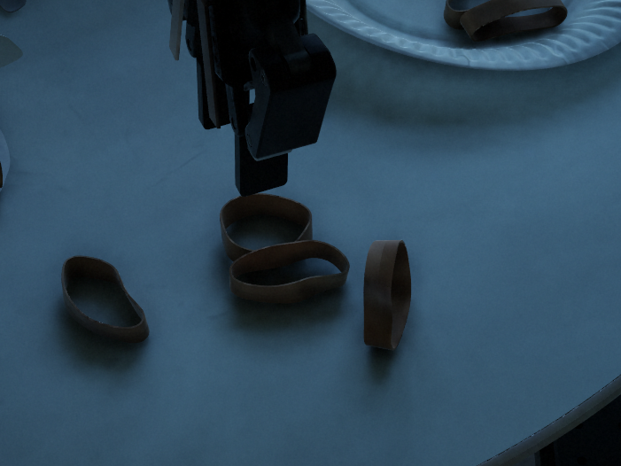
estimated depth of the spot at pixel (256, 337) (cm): 79.9
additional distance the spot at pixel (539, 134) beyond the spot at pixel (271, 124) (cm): 20.8
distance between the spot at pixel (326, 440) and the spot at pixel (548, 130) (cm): 22.5
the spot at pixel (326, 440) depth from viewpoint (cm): 75.9
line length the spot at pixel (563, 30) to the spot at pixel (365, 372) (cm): 25.2
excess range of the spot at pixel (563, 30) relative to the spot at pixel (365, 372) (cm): 15.5
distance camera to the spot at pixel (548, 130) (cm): 89.6
